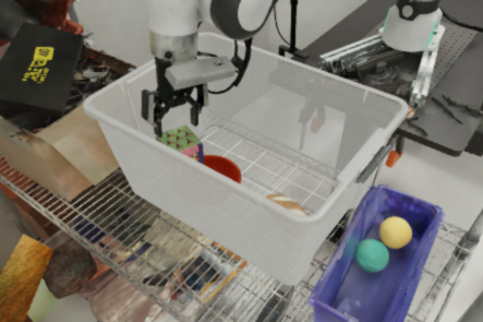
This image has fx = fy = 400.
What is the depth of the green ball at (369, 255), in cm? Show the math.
Real span ≈ 6.6 cm
Opposite edges: (354, 255), (389, 255)
Apparent span = 389 - 354 = 35 px
Distance = focal length * real span / apparent span = 400 * 6.6 / 35 = 75.4 cm
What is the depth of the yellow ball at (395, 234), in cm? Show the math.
Real span ≈ 6.7 cm
Opposite edges: (395, 216), (395, 248)
Apparent span = 248 - 216 = 32 px
Distance = focal length * real span / apparent span = 400 * 6.7 / 32 = 83.8 cm
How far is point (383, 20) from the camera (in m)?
1.49
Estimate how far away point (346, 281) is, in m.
0.81
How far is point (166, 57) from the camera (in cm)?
73.2
